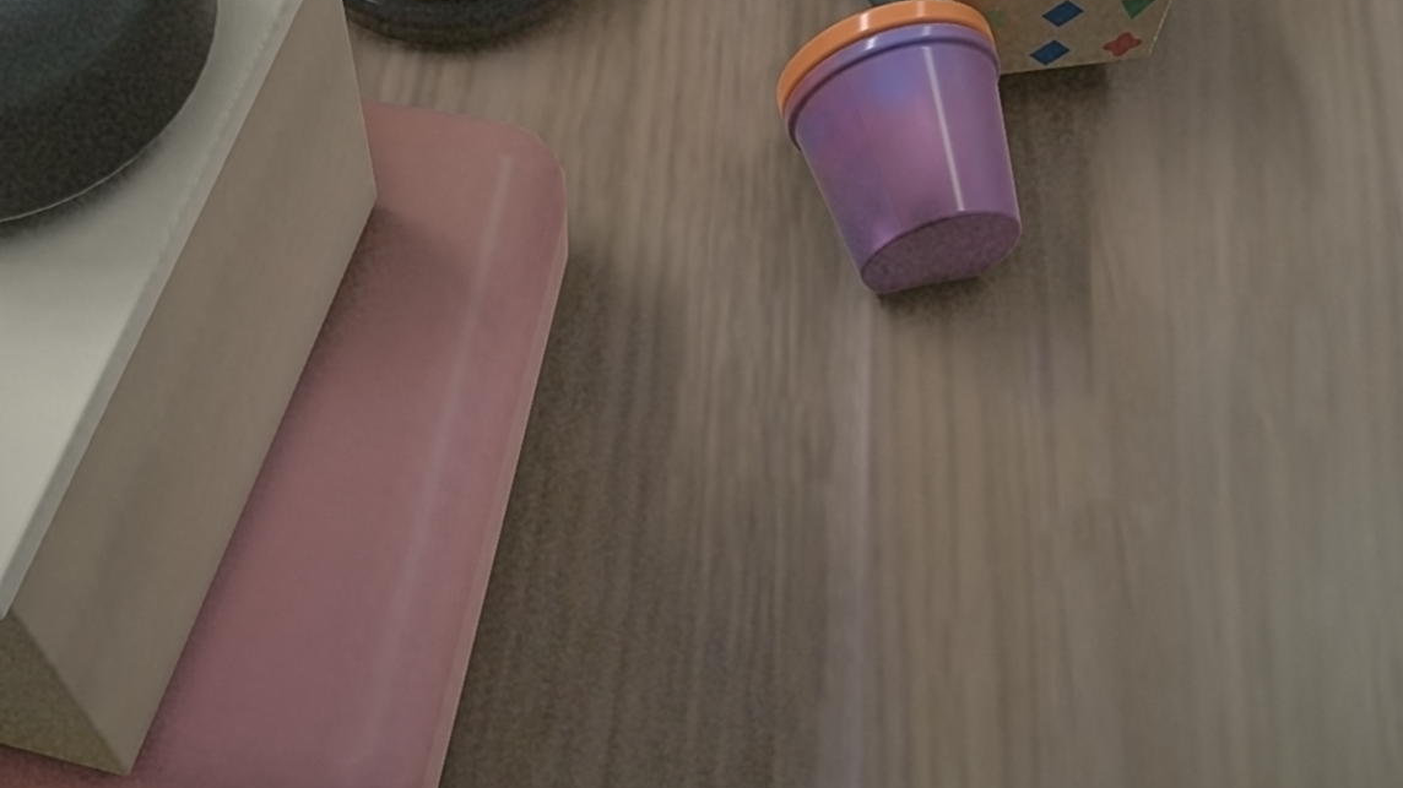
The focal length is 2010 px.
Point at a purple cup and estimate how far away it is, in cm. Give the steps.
Location: (881, 147)
Edges: (810, 170), (1003, 122)
Span in the image = sqrt((1003 - 810)^2 + (170 - 122)^2) = 199 px
True span: about 5.1 cm
Depth = focal length * true span / span in the image = 2010 * 5.1 / 199 = 51.5 cm
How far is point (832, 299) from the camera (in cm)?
52.6
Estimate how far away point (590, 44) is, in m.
0.561
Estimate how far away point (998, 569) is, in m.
0.491
